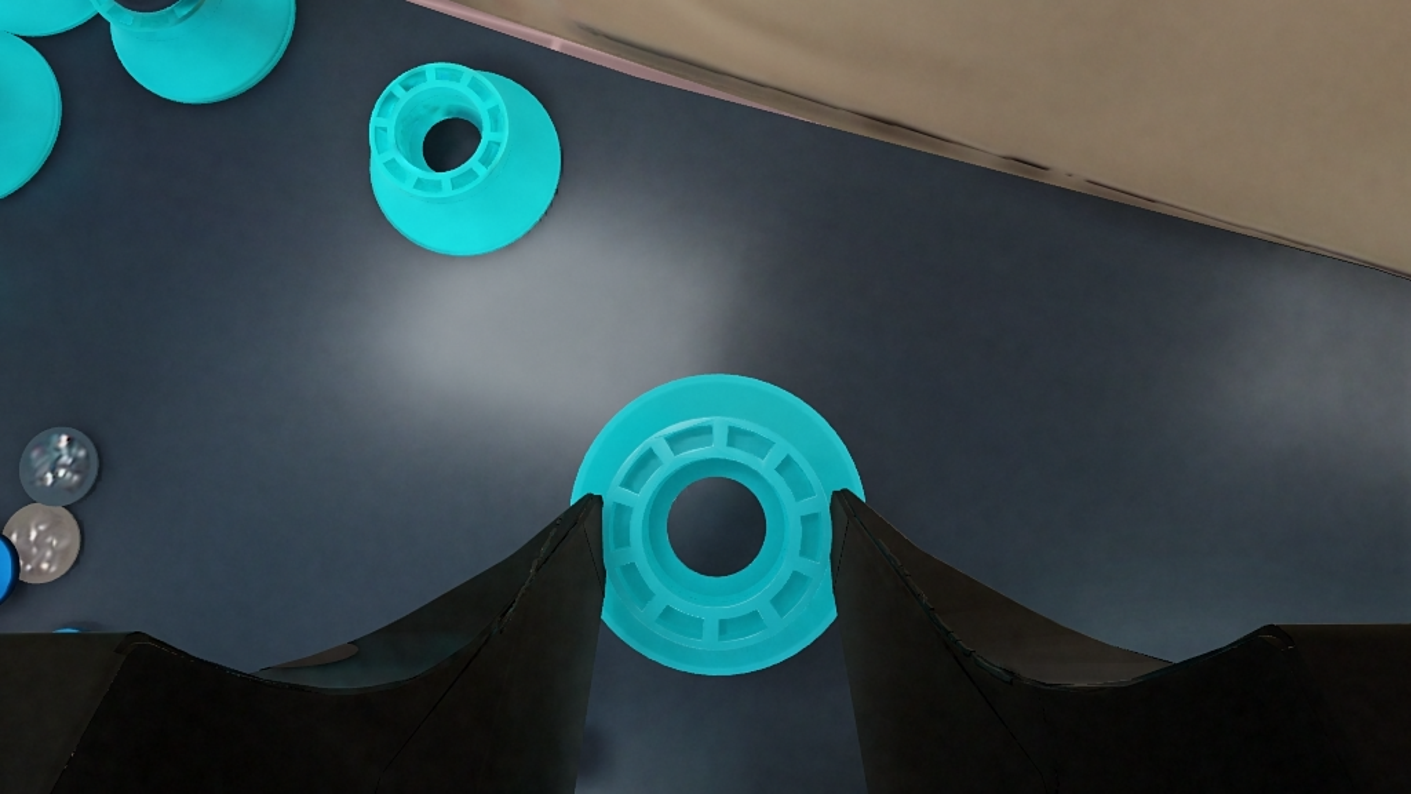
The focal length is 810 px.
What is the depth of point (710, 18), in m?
0.247
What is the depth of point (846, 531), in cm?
12.8
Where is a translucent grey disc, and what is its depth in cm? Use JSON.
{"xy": [69, 461], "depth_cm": 25.7}
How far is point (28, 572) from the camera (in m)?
0.254
